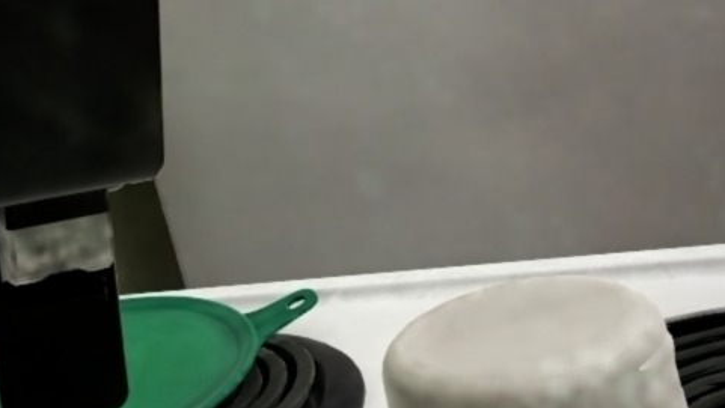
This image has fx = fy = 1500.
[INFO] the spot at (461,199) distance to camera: 95.1cm
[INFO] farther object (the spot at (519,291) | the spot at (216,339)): the spot at (216,339)
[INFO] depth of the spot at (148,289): 114.9cm
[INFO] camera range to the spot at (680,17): 86.4cm
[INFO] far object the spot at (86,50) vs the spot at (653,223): the spot at (653,223)
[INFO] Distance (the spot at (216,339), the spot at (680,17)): 35.5cm
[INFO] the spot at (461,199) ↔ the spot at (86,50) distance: 75.8cm
